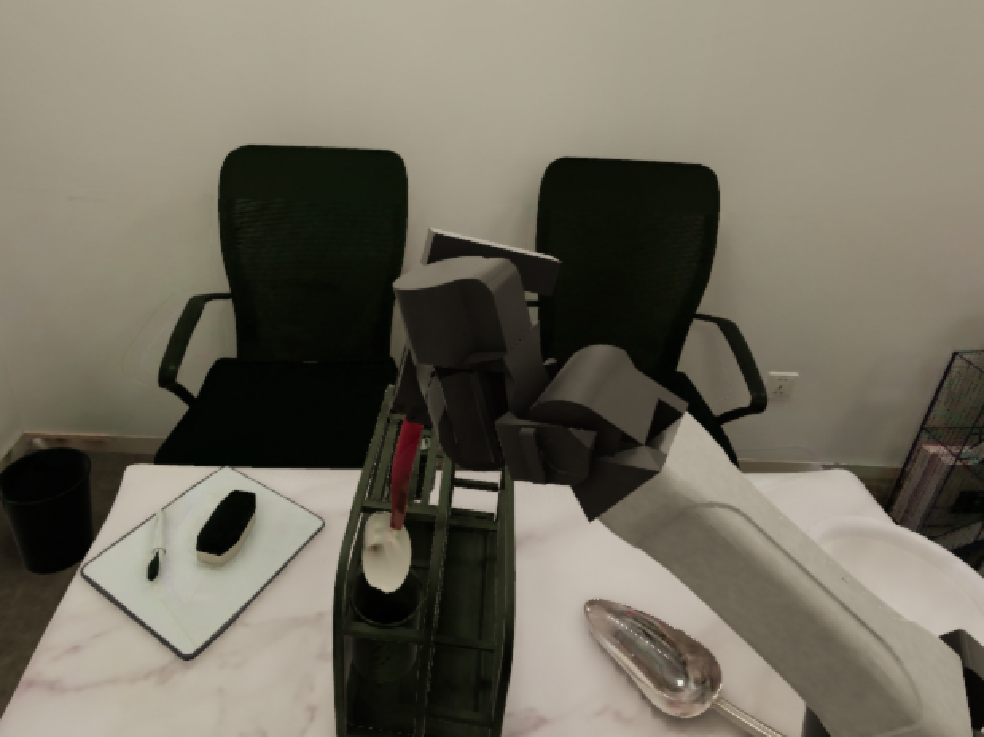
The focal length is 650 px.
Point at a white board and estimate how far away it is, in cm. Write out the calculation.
Position in the image: (183, 602)
Edges: (133, 619), (262, 484)
Size in the image = √((262 − 133)² + (619 − 484)²) = 187 px
True size ≈ 25.7 cm
Depth = focal length × true size / size in the image = 650 × 25.7 / 187 = 89.3 cm
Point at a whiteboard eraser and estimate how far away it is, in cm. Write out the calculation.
Position in the image: (236, 514)
Edges: (208, 564), (245, 492)
Size in the image = √((245 − 208)² + (564 − 492)²) = 81 px
True size ≈ 11.6 cm
Depth = focal length × true size / size in the image = 650 × 11.6 / 81 = 93.1 cm
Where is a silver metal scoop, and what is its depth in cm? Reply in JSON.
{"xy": [645, 643], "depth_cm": 83.3}
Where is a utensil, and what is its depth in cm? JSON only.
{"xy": [395, 554], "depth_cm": 61.6}
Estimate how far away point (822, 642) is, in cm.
31.5
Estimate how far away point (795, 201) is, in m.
1.759
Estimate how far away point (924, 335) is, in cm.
194.1
